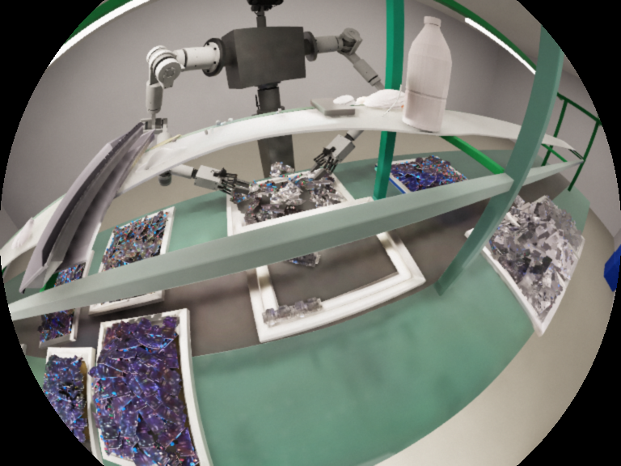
What's the range from the camera to the pale bottle @ (421,111)?
A: 321 mm
B: 557 mm
C: 185 mm
D: 106 mm
-> A
I want to know how far the spot at pixel (534,269) is from the flat grey box @ (320,105).
A: 203 mm
B: 97 mm
C: 425 mm
D: 887 mm
-> D
Is it the case that the spot at pixel (430,221) lies farther from the camera than the flat grey box @ (320,105)?
A: Yes
B: No
-> A
Which one is more distant from the lens: the spot at pixel (304,277) or the spot at pixel (279,220)?
A: the spot at pixel (279,220)
B: the spot at pixel (304,277)
-> A
Estimate depth: the spot at pixel (534,269).
A: 458 mm
B: 214 mm
-> A
how far is the pale bottle @ (421,111) from the spot at pixel (356,134) in real life
A: 510 mm
B: 133 mm
C: 997 mm
D: 260 mm
-> A
The spot at pixel (263,335) nearer to the lens than the spot at pixel (356,134)?
A: No
B: Yes
-> B
